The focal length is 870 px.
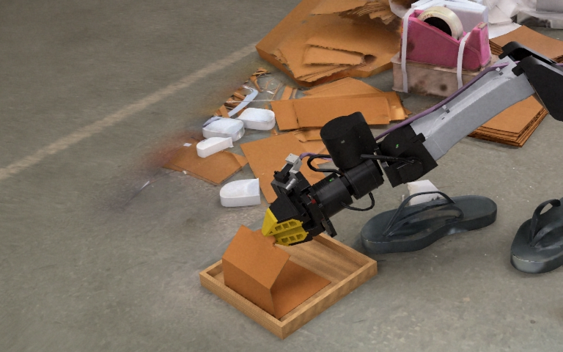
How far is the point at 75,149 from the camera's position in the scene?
187.5 cm

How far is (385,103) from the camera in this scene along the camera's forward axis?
189.3 centimetres

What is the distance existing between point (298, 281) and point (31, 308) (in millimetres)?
440

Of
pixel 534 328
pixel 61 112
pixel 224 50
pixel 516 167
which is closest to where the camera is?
pixel 534 328

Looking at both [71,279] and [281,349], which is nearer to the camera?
[281,349]

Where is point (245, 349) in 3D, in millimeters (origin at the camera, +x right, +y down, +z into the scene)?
(-54, 257, 1285)

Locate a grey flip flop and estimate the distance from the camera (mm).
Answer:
(429,223), 1469 mm

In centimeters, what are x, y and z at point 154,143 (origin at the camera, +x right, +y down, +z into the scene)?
(-27.4, -7.0, 186.3)

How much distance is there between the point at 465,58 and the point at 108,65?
3.055ft

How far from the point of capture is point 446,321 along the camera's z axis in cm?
129.6

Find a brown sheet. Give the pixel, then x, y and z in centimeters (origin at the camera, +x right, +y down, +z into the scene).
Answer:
(282,283), at (0.2, 17.3, 139.2)

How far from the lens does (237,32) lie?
236.2 cm

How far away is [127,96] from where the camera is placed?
81.85 inches

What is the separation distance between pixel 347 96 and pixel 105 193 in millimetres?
593

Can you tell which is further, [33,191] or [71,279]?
[33,191]

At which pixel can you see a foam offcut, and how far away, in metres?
(242,187), 1.634 metres

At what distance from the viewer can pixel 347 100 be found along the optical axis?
75.70 inches

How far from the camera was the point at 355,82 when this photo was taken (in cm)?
201.9

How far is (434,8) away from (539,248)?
69.0 cm

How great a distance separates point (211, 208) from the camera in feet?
5.320
